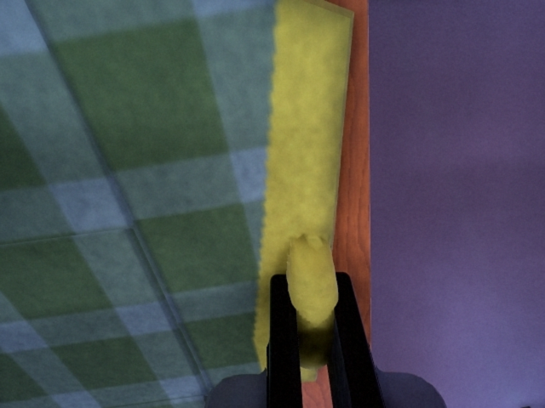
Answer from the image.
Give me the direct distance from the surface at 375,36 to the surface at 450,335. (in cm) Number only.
26.9

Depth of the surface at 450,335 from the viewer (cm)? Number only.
29.6

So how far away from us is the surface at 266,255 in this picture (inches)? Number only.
3.4

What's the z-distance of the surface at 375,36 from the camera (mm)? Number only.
155

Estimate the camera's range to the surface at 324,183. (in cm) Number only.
7.6

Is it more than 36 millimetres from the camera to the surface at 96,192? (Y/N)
Y.

